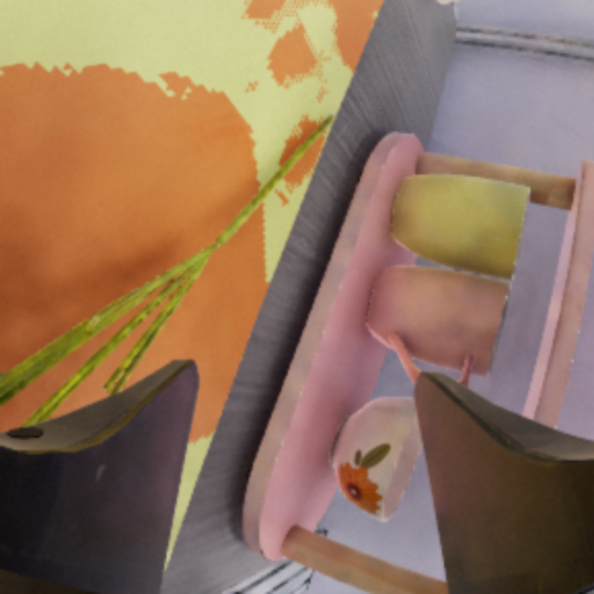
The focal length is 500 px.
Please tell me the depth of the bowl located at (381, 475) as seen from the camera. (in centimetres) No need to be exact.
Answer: 36
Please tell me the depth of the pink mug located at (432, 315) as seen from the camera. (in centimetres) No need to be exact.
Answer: 38
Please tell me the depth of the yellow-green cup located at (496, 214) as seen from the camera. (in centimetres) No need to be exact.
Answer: 37
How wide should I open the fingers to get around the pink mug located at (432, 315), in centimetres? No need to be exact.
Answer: 8
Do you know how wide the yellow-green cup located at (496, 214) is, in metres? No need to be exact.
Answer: 0.08
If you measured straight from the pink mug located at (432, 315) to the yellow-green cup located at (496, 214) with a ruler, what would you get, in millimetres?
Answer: 93
